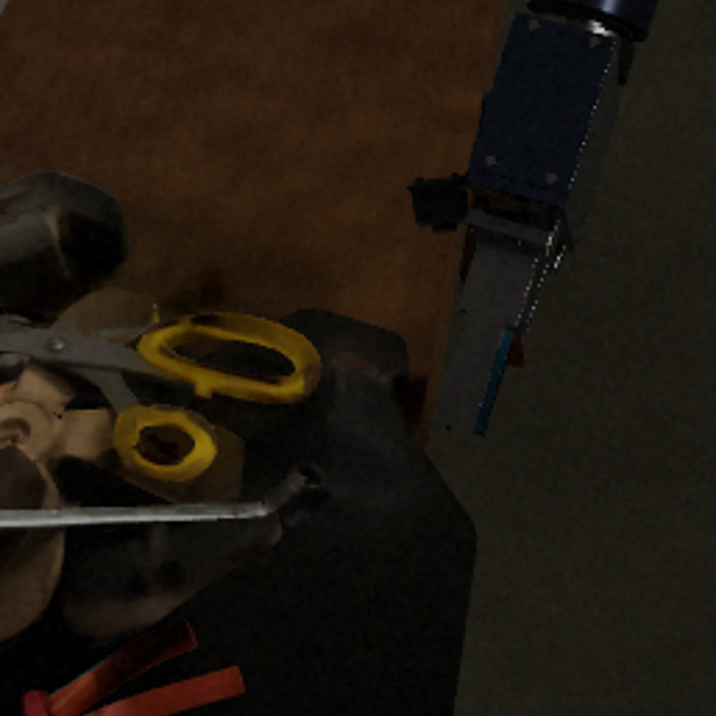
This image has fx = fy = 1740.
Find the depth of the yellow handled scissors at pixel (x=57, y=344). 99.5 centimeters
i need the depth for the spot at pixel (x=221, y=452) 95.8 centimeters
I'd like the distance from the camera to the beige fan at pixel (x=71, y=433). 97.0 centimeters
